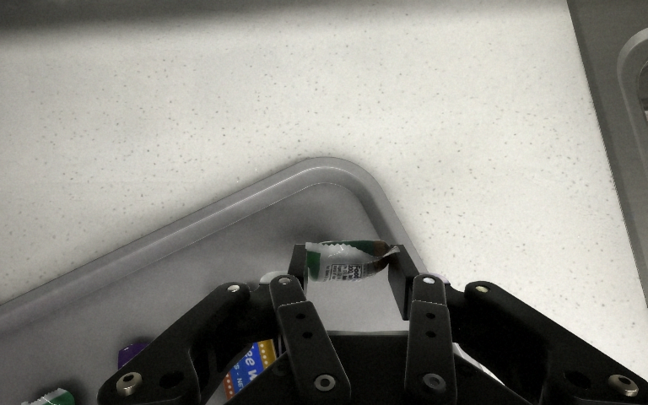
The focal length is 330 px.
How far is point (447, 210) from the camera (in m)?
0.307
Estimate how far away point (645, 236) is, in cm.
29.6
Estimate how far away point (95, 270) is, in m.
0.281
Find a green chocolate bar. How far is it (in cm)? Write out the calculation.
Position in the image: (361, 267)
Edges: (352, 240), (354, 281)
Size in pixels = √((354 − 352)² + (281 − 240)²) = 41 px
Physical size ≈ 2.2 cm
Distance = focal length × physical size / size in pixels = 330 × 2.2 / 41 = 17.7 cm
